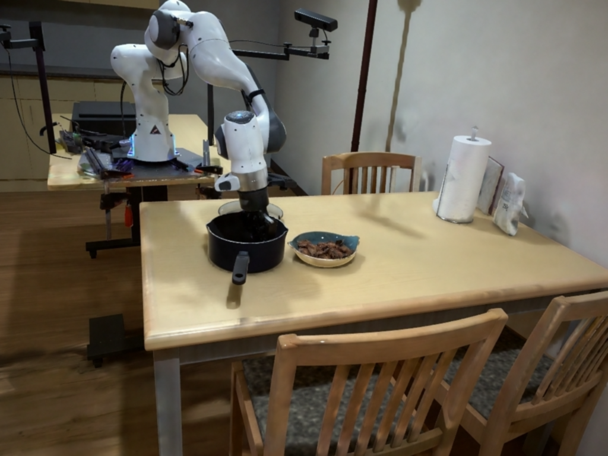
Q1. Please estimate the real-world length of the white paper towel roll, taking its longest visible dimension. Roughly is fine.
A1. 0.3m

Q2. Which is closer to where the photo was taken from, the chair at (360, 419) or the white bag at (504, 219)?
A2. the chair

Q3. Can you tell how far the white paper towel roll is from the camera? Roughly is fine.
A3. 1.5m

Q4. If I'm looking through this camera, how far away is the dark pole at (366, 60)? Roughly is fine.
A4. 2.3m

